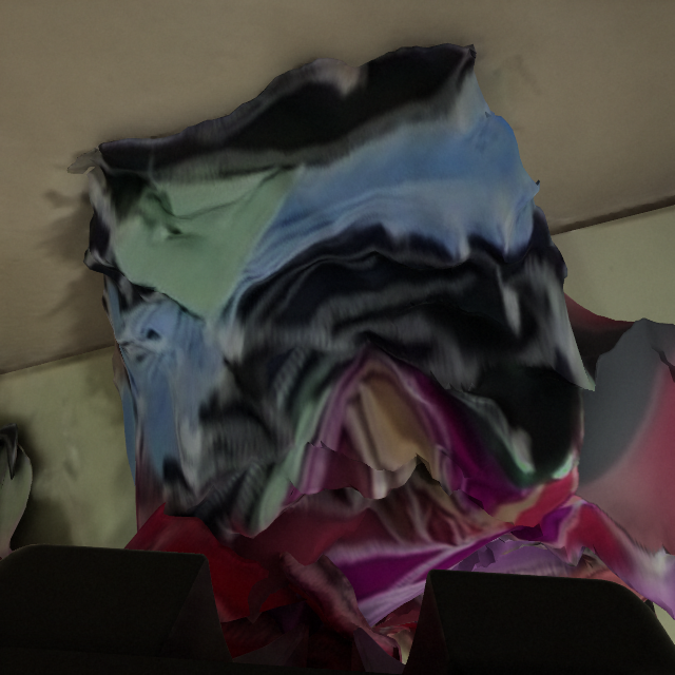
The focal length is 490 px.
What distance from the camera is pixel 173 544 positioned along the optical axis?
5.60 inches

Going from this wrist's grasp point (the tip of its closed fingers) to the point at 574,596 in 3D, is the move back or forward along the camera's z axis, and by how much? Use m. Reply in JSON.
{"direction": "back", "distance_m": 0.098}

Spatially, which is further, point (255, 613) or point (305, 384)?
point (305, 384)

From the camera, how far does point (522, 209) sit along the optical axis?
0.568ft

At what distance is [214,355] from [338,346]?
4.3 centimetres

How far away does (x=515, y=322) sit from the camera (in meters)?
0.158

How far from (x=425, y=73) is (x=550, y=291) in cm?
9.2

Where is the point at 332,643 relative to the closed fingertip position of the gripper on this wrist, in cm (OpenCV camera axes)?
(0.1, 0.2, 0.2)

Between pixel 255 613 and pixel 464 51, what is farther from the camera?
pixel 464 51

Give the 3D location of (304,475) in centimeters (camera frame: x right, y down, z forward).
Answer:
(-1.0, 4.1, 14.5)

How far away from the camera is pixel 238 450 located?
153mm

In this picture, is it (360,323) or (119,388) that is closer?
(360,323)

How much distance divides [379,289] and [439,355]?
3.0 centimetres

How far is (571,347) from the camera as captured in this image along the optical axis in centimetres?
15.2

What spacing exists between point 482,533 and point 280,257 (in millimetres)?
111

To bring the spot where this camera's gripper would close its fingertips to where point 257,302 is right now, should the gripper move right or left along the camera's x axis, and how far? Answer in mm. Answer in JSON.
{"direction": "left", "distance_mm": 26}

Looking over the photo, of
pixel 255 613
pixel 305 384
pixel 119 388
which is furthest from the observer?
pixel 119 388

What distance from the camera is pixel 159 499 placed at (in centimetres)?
16.0

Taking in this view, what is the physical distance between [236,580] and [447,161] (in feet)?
0.482

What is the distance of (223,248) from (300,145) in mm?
47

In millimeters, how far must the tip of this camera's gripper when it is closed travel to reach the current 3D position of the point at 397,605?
26

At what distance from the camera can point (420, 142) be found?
16.9 cm

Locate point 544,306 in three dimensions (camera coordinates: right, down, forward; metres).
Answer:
(0.068, -0.010, 0.160)

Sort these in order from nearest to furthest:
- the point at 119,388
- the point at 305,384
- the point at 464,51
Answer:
1. the point at 305,384
2. the point at 464,51
3. the point at 119,388

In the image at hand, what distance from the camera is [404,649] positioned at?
0.220m

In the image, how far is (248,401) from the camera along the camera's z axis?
159 mm

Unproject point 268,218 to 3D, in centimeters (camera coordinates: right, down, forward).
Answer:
(-2.5, -4.3, 17.7)
